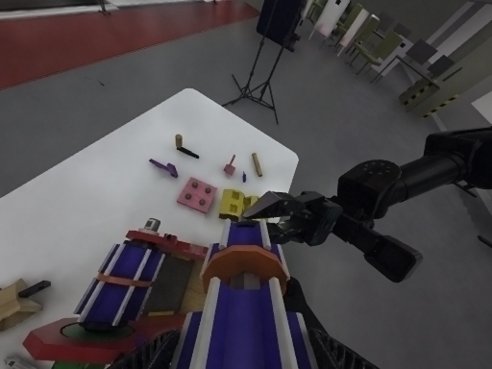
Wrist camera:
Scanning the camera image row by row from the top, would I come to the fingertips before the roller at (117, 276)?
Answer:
No.
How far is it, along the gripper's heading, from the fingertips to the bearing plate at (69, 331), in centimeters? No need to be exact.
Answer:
Around 6cm forward.
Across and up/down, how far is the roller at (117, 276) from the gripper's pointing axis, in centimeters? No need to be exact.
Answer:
Move 16cm left and 4cm down.
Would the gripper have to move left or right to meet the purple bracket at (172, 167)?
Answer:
Going by the photo, left.
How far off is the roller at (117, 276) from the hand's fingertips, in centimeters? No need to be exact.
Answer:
Around 19cm to the roller at (117, 276).
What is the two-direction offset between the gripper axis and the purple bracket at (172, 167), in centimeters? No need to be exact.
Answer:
It's 20cm left and 11cm up in the gripper's frame.
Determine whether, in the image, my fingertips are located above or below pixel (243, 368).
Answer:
The fingertips appear above pixel (243, 368) in the image.
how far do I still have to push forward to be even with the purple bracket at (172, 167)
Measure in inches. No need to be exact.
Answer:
Estimated 13in.
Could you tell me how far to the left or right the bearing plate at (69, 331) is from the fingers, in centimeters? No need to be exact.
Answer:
About 19cm left, I think.
